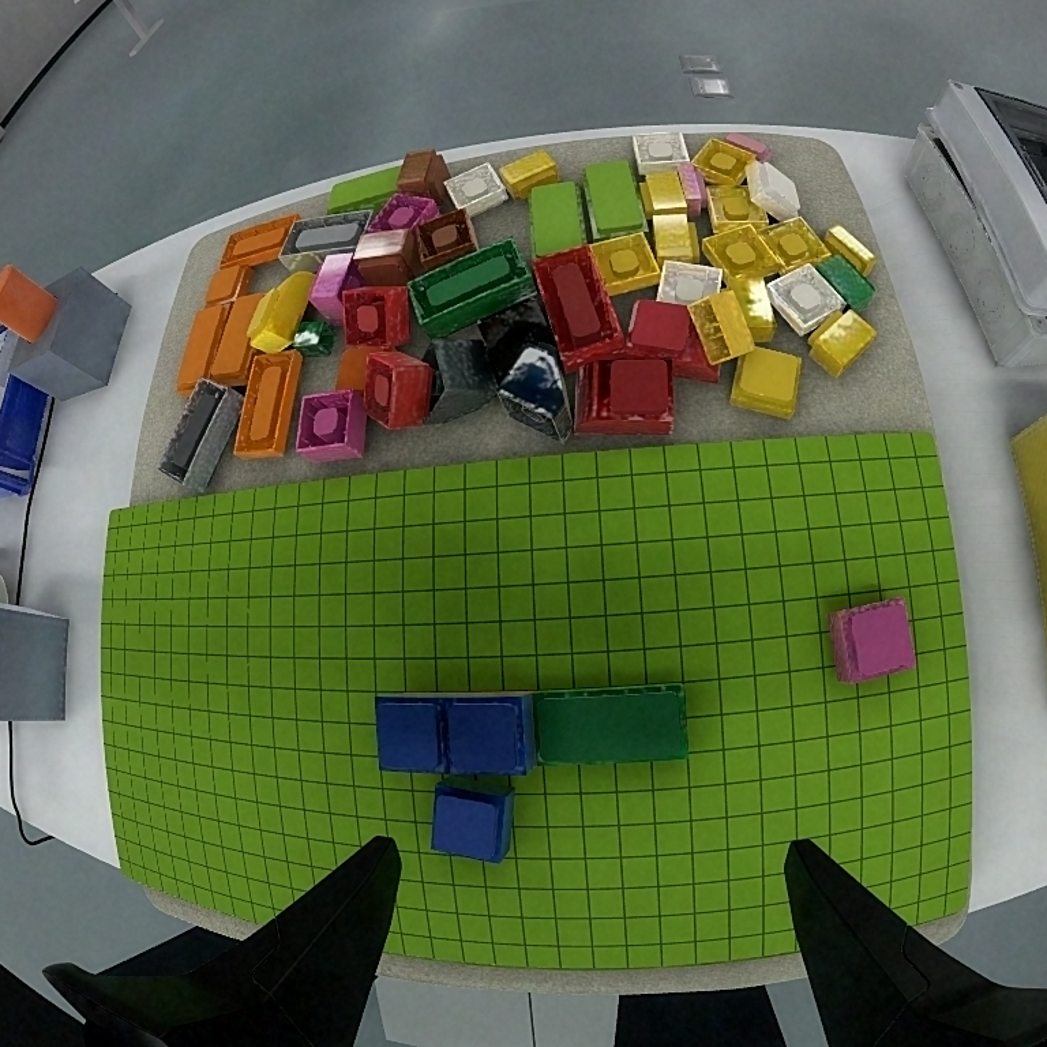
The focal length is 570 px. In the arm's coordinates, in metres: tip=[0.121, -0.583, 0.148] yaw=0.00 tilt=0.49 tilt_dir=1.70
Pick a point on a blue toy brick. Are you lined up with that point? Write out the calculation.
Blue toy brick: at (462, 818)
Where the gripper would land: (618, 763)
Error right in the picture ≈ -0.065 m
Error up in the picture ≈ -0.026 m
Picture right, in the arm's axes = (cos(yaw), sin(yaw)) = (cos(0.00), sin(0.00)) = (1.000, 0.000)
Picture up, in the arm's axes = (-sin(yaw), cos(yaw)) = (0.000, 1.000)
Move = error right · picture right + error up · picture up = -0.065 · (1.000, 0.000) + (-0.026) · (0.000, 1.000) = (-0.065, -0.026) m
Goal = tip + move = (0.121, -0.583) + (-0.065, -0.026) = (0.056, -0.609) m
Length of the move = √((-0.065)² + (-0.026)²) = 0.070 m
Lined up (within 0.02 m)? 0.070 ≥ 0.02, so no
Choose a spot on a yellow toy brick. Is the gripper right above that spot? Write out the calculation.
Yellow toy brick: at (761, 382)
Where the gripper would land: (618, 763)
Error right in the picture ≈ 0.071 m
Error up in the picture ≈ 0.173 m
Picture right, in the arm's axes = (cos(yaw), sin(yaw)) = (cos(0.00), sin(0.00)) = (1.000, 0.000)
Picture up, in the arm's axes = (-sin(yaw), cos(yaw)) = (0.000, 1.000)
Move = error right · picture right + error up · picture up = 0.071 · (1.000, 0.000) + 0.173 · (0.000, 1.000) = (0.071, 0.173) m
Goal = tip + move = (0.121, -0.583) + (0.071, 0.173) = (0.192, -0.410) m
Length of the move = √(0.071² + 0.173²) = 0.187 m
Lined up (within 0.02 m)? 0.187 ≥ 0.02, so no
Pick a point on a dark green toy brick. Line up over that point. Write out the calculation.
Dark green toy brick: at (460, 284)
Where the gripper would land: (618, 763)
Error right in the picture ≈ -0.082 m
Error up in the picture ≈ 0.235 m
Picture right, in the arm's axes = (cos(yaw), sin(yaw)) = (cos(0.00), sin(0.00)) = (1.000, 0.000)
Picture up, in the arm's axes = (-sin(yaw), cos(yaw)) = (0.000, 1.000)
Move = error right · picture right + error up · picture up = -0.082 · (1.000, 0.000) + 0.235 · (0.000, 1.000) = (-0.082, 0.235) m
Goal = tip + move = (0.121, -0.583) + (-0.082, 0.235) = (0.039, -0.348) m
Length of the move = √((-0.082)² + 0.235²) = 0.249 m
Already lined up (within 0.02 m)? 0.249 ≥ 0.02, so no
